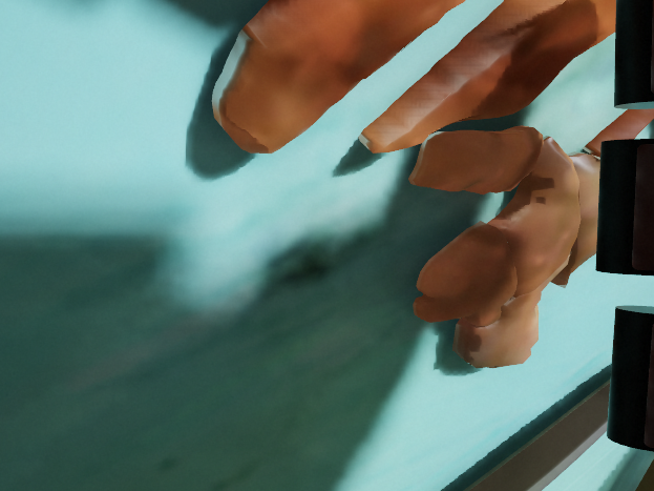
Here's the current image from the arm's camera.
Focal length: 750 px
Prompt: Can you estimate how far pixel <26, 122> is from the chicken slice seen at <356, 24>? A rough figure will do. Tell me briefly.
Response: About 6 cm, straight-line.

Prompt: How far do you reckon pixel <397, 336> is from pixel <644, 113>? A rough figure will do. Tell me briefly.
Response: I get 9 cm.

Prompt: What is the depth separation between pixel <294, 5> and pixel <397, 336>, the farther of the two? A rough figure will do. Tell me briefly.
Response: I'd say 8 cm.

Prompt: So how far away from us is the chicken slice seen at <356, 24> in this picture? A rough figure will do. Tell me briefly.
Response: Depth: 13 cm.

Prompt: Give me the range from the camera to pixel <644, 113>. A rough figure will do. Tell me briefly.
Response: Estimated at 20 cm.

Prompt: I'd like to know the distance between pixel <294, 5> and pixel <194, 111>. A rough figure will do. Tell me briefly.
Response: roughly 3 cm

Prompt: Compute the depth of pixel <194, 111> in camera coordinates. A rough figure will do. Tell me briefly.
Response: 15 cm or so.

